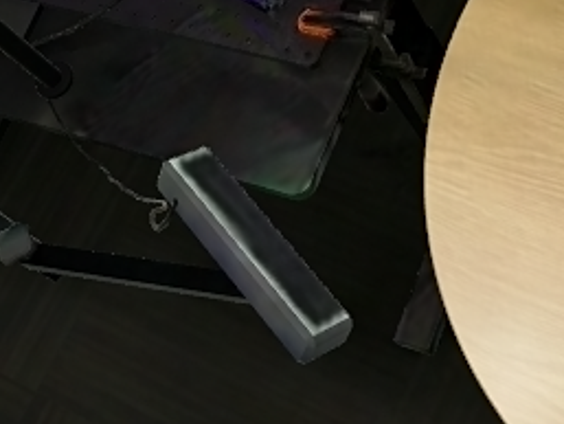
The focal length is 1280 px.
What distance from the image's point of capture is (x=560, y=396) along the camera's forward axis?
1204 mm

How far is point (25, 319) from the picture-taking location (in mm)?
2351

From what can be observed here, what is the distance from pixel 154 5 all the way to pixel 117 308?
920mm

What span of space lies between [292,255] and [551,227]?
47.6cm

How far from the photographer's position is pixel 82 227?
237.9 centimetres

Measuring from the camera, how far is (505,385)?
1.227m

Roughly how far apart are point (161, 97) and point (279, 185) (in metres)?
0.192

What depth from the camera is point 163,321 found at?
224.4cm

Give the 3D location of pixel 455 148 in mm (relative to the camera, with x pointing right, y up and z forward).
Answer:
(182, 67, 1338)

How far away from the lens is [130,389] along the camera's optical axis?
87.39 inches

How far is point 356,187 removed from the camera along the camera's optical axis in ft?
7.214

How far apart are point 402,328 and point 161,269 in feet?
3.410

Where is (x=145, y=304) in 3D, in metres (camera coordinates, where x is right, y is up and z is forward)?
(-0.236, -0.160, 2.270)

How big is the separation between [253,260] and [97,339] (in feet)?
4.813

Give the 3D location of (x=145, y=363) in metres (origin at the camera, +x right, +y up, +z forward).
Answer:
(-0.231, -0.258, 2.227)

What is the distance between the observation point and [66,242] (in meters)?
2.379

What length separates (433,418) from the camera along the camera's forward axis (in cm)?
200.3
